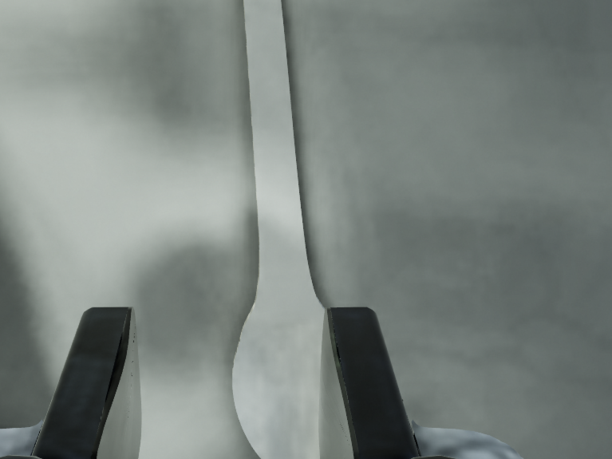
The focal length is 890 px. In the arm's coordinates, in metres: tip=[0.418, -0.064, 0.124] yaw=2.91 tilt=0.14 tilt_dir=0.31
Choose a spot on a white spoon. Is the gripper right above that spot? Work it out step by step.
White spoon: at (288, 401)
Spot straight below the gripper: (278, 136)
Offset right in the picture ≈ 0.004 m
Offset up in the picture ≈ -0.078 m
Picture right, in the arm's axes = (cos(yaw), sin(yaw)) = (cos(2.91), sin(2.91)) = (-0.973, 0.230)
Picture up, in the arm's axes = (-sin(yaw), cos(yaw)) = (-0.230, -0.973)
Move = offset right × picture right + offset up × picture up = 0.004 × (-0.973, 0.230) + (-0.078) × (-0.230, -0.973) = (0.014, 0.077) m
Goal = tip + move = (0.418, -0.064) + (0.014, 0.077) = (0.432, 0.013) m
Distance to move = √(0.014² + 0.077²) = 0.078 m
Lined up (within 0.02 m)? 0.078 ≥ 0.02, so no
